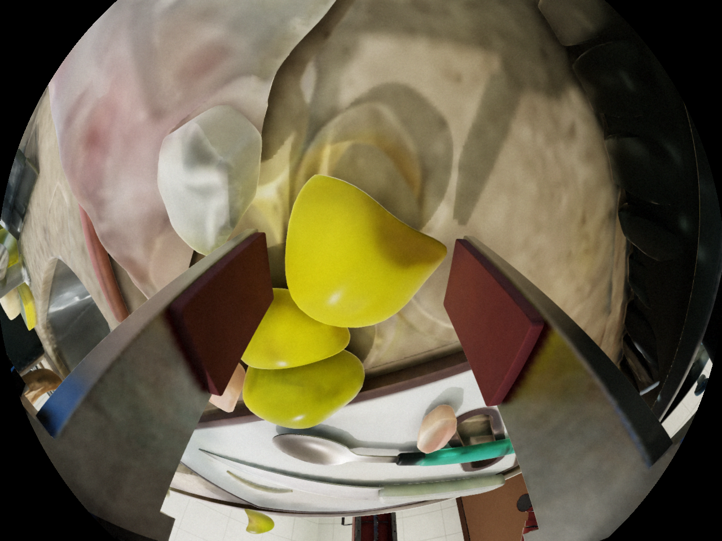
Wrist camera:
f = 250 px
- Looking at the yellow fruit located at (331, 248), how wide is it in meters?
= 0.039
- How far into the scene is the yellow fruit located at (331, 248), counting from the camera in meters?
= 0.056
